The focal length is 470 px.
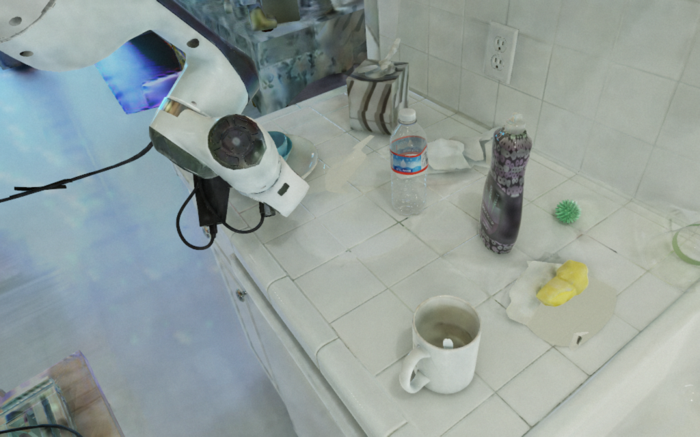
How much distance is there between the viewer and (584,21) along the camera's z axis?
789mm

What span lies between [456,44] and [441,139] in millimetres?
255

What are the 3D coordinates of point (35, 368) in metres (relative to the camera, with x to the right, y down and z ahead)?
(-1.195, 0.571, 1.789)

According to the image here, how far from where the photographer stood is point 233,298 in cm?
140.5

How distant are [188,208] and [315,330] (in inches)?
76.88

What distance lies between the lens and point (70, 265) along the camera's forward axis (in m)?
2.208

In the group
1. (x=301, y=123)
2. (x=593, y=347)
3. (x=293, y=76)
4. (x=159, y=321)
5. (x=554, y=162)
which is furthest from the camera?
(x=293, y=76)

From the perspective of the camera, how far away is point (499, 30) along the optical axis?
3.061 feet

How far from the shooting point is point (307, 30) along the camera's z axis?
2311 millimetres

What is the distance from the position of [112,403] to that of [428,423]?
4.830 ft

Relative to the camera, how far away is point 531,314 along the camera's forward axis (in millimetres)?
684

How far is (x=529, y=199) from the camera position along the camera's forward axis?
88.1 centimetres

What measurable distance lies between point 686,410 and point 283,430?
1141mm

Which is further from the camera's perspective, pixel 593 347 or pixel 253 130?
pixel 593 347

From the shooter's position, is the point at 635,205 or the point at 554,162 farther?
the point at 554,162

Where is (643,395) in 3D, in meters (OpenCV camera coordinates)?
(0.455, 0.274, 0.728)

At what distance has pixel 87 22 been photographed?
43.3 cm
